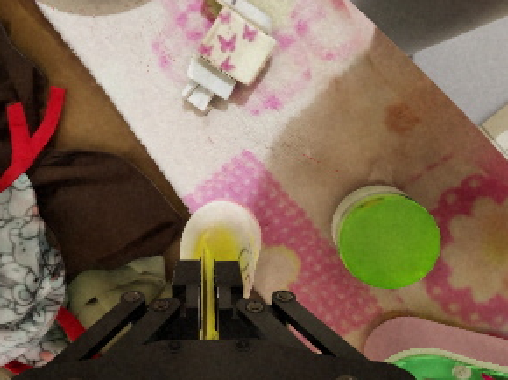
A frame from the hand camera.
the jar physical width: 2.9 inches
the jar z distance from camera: 12.6 inches
